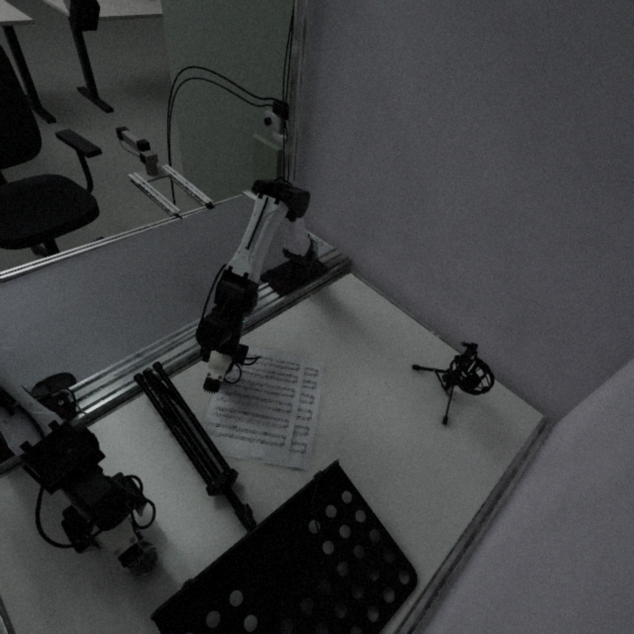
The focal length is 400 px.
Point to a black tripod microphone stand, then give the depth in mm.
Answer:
(471, 381), 844 mm

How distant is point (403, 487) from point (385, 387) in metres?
0.256

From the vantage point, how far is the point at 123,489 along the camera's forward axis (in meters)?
0.588

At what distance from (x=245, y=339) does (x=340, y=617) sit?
658 mm

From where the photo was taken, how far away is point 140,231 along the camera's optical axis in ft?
4.427

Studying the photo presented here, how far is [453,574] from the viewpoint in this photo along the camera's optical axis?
0.785 meters

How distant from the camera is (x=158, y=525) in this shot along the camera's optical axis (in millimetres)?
762

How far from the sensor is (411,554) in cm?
78.2

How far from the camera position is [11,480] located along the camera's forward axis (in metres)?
0.783

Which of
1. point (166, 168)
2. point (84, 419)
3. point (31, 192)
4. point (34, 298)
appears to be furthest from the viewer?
point (31, 192)

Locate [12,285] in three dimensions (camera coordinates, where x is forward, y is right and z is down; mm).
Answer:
(1123, -862, -88)

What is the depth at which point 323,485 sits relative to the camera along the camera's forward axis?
0.789 meters

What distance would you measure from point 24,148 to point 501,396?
228.5cm

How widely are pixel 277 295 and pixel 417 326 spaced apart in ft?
1.429

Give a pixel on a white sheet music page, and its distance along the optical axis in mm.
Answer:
(307, 413), 962 mm

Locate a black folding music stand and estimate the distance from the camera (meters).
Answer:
[283,543], 0.718 meters

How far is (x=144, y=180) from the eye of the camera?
155.4 centimetres

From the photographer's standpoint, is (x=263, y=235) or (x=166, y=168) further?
(x=166, y=168)

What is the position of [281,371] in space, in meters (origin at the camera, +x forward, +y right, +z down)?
(1.033, -0.092, 0.143)

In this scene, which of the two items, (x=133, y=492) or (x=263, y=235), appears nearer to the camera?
(x=133, y=492)
